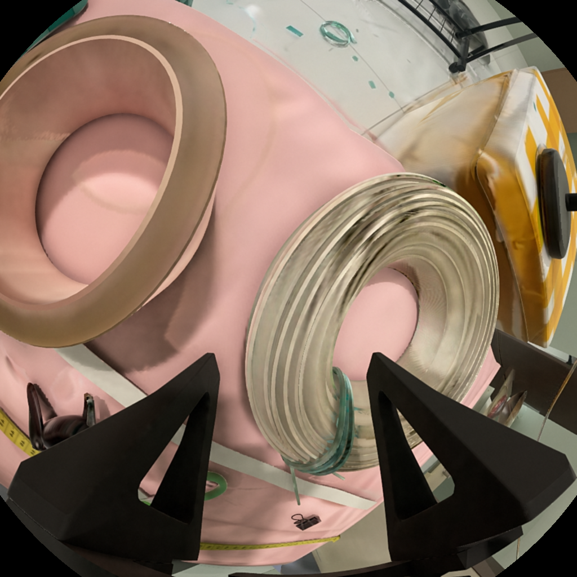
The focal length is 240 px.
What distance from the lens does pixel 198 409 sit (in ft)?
0.244

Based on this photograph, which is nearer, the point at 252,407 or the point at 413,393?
the point at 413,393

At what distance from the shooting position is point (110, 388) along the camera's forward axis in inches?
3.42

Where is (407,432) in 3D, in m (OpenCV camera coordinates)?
(0.066, 0.080, 0.109)

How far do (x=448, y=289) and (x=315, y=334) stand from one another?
0.294 ft

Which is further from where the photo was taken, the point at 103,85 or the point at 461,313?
the point at 461,313

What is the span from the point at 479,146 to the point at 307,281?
0.657 feet

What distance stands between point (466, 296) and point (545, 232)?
0.396 ft

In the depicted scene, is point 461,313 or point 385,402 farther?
point 461,313

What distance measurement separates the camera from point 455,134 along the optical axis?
0.579ft

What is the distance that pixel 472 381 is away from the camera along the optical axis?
0.377 feet

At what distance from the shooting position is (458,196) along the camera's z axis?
7.9cm

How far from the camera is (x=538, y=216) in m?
0.117

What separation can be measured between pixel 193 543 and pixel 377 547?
0.601 meters

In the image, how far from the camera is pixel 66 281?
0.070 m

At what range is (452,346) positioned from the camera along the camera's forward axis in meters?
0.119

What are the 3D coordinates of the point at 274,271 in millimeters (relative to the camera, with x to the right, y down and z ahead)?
(-4, -5, 71)
